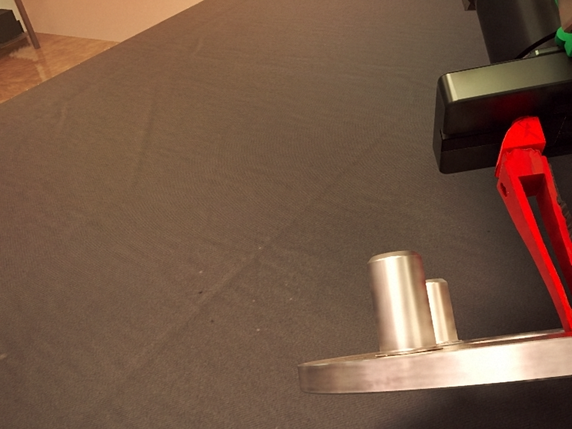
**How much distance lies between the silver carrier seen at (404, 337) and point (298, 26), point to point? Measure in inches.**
25.4 inches

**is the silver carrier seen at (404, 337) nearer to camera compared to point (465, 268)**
yes

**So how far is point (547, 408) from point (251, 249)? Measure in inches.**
7.8 inches

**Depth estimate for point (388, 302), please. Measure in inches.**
6.0 inches

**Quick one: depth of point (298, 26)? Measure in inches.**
29.1 inches

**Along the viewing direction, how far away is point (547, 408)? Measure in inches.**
10.6 inches

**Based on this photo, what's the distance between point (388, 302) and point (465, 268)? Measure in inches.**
8.3 inches

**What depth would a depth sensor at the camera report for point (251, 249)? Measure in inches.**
15.6 inches

